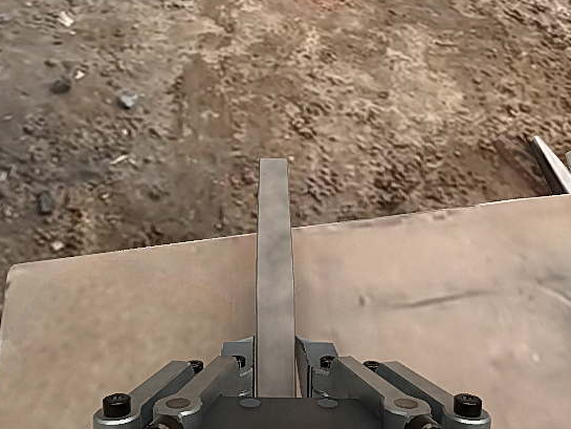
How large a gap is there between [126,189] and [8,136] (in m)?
0.116

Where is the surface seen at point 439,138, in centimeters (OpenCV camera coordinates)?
(15.2, -7.5, 53.8)

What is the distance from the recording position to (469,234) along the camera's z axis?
297 millimetres

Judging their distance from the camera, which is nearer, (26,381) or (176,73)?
(26,381)

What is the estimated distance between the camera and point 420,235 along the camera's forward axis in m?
0.294

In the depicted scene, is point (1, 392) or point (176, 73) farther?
point (176, 73)

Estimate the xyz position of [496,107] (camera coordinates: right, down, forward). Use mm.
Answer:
(218, -111, 564)

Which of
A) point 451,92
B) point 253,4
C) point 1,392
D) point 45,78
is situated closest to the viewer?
point 1,392

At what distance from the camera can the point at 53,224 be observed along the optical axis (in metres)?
0.442

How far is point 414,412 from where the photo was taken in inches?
4.69

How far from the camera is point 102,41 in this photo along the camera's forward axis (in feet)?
1.865

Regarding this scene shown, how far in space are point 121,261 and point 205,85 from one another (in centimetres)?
32.0

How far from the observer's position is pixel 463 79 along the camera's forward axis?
1.907 ft

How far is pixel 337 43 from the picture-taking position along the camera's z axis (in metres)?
0.593

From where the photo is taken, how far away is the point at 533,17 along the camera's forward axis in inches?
24.91

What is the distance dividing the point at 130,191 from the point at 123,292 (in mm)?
230

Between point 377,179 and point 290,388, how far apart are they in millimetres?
323

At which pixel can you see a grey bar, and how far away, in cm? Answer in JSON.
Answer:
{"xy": [277, 307], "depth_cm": 22.7}
